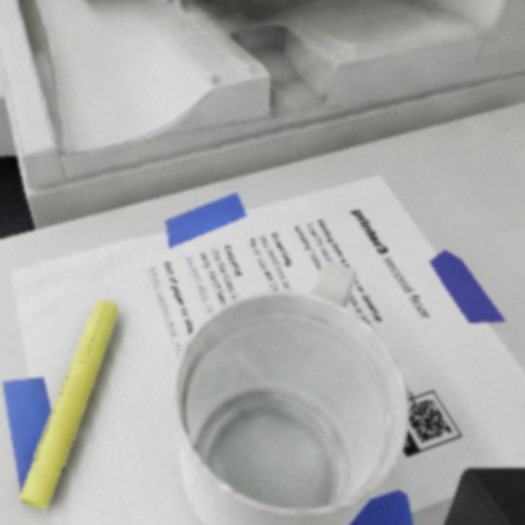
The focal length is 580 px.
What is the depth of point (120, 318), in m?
0.367
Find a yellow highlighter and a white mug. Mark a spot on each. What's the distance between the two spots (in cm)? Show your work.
Yellow highlighter: at (54, 454), depth ≈ 29.9 cm
White mug: at (243, 402), depth ≈ 30.6 cm
Difference across the image ≈ 10.1 cm
Depth difference = 30.6 − 29.9 = 0.7 cm
Total distance = √(difference across the image² + depth difference²) = √(10.1² + 0.7²) = 10.1 cm
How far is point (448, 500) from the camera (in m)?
0.301
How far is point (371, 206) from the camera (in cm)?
42.4
